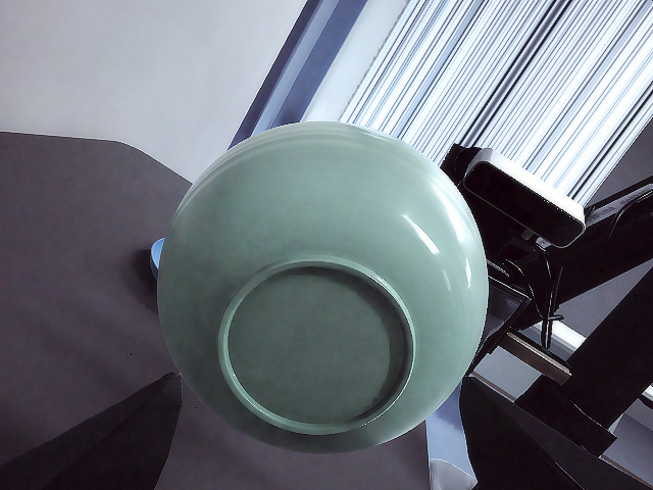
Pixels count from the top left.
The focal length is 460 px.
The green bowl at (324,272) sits 13.7 cm from the camera.
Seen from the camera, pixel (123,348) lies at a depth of 43.2 cm.
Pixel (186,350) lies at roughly 15.4 cm from the camera.
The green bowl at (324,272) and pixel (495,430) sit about 6.1 cm from each other.
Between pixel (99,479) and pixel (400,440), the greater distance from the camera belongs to pixel (400,440).
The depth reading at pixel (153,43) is 93.1 cm.
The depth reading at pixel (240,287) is 13.8 cm.
